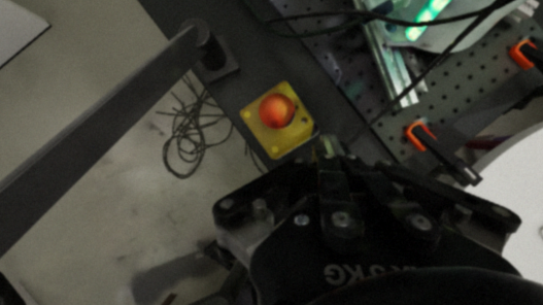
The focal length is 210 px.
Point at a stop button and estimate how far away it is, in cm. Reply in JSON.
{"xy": [267, 121], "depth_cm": 22.2}
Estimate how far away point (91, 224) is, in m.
1.01
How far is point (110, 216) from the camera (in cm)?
101.7
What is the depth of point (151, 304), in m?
0.98
